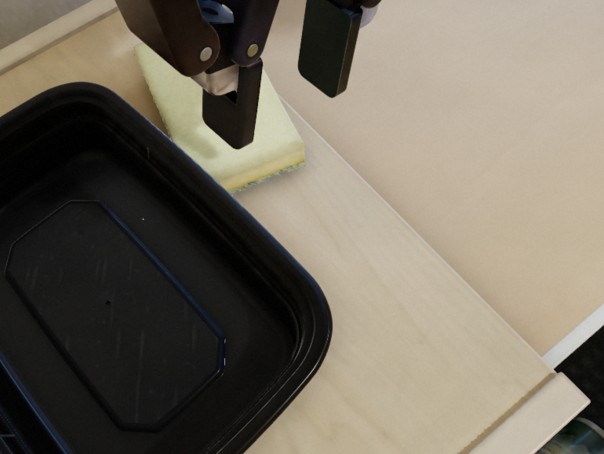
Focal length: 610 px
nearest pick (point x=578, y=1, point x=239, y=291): Point x=239, y=291
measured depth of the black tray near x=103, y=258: 327 mm
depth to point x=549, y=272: 351 mm
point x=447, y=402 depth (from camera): 283 mm
